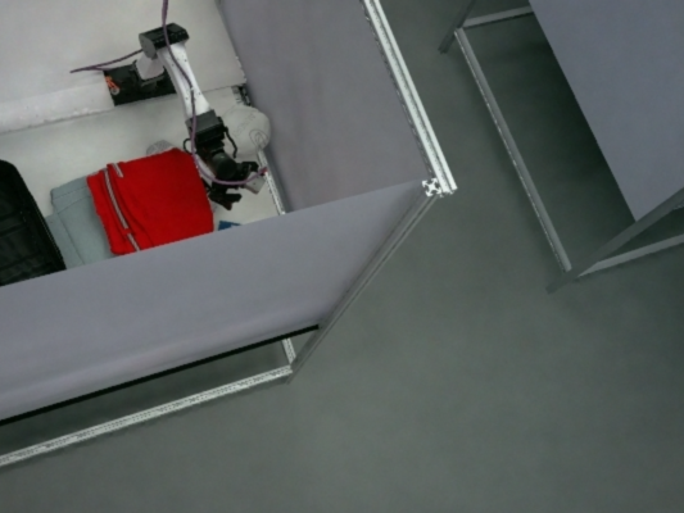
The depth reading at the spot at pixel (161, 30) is 2.21 m.
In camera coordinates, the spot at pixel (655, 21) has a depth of 2.56 m.
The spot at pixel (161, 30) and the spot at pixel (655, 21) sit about 1.38 m from each other.
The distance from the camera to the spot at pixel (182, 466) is 3.03 m.
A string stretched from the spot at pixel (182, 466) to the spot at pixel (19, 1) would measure 1.56 m.
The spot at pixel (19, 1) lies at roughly 2.61 m from the camera.
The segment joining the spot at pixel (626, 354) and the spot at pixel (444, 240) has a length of 0.84 m.
